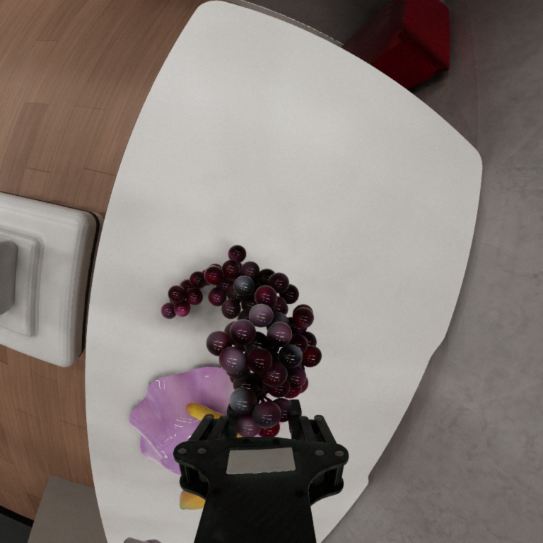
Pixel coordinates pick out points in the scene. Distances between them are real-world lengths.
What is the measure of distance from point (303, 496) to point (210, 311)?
0.253m

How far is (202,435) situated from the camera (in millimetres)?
136

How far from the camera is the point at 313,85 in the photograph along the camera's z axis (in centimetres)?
30.4

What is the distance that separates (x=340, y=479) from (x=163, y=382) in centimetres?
25.4

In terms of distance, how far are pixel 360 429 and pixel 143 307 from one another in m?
0.432

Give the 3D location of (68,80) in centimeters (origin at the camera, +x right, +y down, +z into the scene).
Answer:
(-86.1, -80.7, 71.6)

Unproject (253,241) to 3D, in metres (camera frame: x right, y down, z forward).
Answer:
(-0.021, -0.035, 0.318)

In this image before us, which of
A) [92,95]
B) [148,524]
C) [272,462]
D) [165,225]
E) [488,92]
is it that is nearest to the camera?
[272,462]

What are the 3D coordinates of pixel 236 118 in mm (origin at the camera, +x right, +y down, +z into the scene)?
(-42, -182, 287)

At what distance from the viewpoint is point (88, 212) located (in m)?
0.684

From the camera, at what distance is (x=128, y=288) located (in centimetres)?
28.5

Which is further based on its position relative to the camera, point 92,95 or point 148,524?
point 92,95

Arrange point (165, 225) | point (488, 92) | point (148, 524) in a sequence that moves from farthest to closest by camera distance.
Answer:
point (488, 92)
point (148, 524)
point (165, 225)

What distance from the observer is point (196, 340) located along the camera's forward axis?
0.318 metres

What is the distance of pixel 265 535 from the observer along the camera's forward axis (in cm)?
6.4

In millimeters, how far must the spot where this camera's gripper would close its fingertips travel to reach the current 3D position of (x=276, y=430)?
16

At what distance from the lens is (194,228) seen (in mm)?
296

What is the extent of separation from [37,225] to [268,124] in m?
0.706

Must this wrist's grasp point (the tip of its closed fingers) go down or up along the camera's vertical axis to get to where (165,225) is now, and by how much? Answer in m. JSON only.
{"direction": "up", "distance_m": 0.155}

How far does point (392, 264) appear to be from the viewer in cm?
38.4

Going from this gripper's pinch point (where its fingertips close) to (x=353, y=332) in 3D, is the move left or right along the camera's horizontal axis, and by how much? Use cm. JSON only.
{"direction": "right", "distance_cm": 12.6}

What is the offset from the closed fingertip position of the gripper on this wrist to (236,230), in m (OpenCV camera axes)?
(-0.035, -0.151, 0.130)

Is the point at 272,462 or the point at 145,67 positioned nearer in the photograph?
the point at 272,462

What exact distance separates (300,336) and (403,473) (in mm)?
519

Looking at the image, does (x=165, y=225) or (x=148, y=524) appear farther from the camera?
(x=148, y=524)

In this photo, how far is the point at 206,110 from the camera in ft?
0.903

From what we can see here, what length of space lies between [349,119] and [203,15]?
25.6cm
